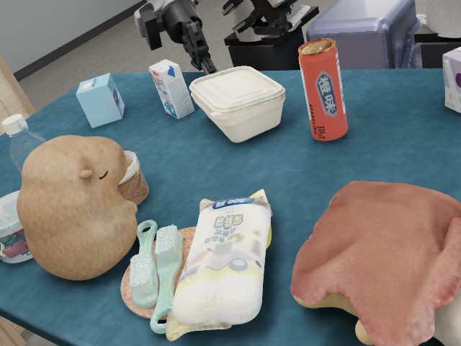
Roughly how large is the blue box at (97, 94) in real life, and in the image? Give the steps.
Actual size ≈ 10.6 cm
Opposite edges: (91, 79), (110, 122)
Size in pixels = √((110 - 91)² + (122 - 79)²) = 47 px
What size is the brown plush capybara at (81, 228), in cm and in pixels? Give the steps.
Actual size ≈ 18.5 cm
Opposite edges: (61, 136), (92, 278)
Size in pixels = √((92 - 61)² + (278 - 136)²) = 145 px
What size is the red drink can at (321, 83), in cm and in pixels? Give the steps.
Actual size ≈ 15.5 cm
Opposite edges: (316, 39), (329, 141)
Size in pixels = √((329 - 316)² + (141 - 39)²) = 103 px
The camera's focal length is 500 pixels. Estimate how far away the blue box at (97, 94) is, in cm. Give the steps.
Distance from the camera = focal length × actual size / size in pixels = 500 × 10.6 / 47 = 112.8 cm
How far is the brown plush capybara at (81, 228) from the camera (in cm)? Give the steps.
Distance from the camera = focal length × actual size / size in pixels = 500 × 18.5 / 145 = 63.8 cm
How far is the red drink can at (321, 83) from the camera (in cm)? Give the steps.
Distance from the camera = focal length × actual size / size in pixels = 500 × 15.5 / 103 = 75.2 cm
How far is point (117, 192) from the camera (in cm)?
67.2
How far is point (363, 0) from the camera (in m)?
1.218
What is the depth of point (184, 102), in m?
1.006
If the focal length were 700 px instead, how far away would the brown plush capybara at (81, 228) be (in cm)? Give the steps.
Distance from the camera = focal length × actual size / size in pixels = 700 × 18.5 / 145 = 89.3 cm
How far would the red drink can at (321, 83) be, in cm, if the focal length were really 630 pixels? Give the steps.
Distance from the camera = focal length × actual size / size in pixels = 630 × 15.5 / 103 = 94.8 cm
